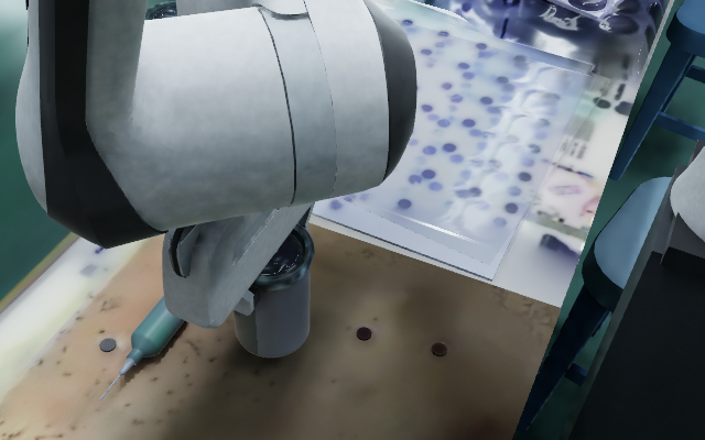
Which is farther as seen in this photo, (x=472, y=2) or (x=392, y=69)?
(x=472, y=2)

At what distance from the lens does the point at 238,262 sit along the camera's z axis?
50.6 cm

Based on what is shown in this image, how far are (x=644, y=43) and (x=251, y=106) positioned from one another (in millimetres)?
772

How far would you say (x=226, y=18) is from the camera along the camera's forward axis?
36.4cm

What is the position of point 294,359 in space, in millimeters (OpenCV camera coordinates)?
(-47, 112, 665)

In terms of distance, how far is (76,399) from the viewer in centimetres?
63.0

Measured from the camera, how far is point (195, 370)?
65.4 cm

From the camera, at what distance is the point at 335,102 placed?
0.356m

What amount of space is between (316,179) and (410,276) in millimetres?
372

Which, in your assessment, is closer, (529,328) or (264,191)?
(264,191)

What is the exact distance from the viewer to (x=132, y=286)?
2.331 feet

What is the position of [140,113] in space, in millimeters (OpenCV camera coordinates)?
(-85, -42, 329)

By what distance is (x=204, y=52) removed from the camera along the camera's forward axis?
348mm

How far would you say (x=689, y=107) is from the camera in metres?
2.220

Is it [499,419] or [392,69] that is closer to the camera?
[392,69]

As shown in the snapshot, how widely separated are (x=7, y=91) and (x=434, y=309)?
1.816 ft

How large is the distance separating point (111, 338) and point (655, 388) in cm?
57.3
